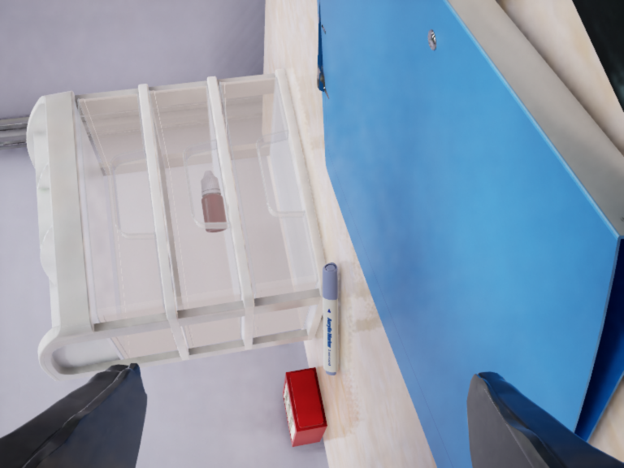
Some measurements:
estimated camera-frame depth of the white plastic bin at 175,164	65 cm
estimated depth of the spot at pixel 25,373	88 cm
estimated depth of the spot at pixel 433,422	36 cm
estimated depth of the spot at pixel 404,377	40 cm
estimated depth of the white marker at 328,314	60 cm
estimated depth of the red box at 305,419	76 cm
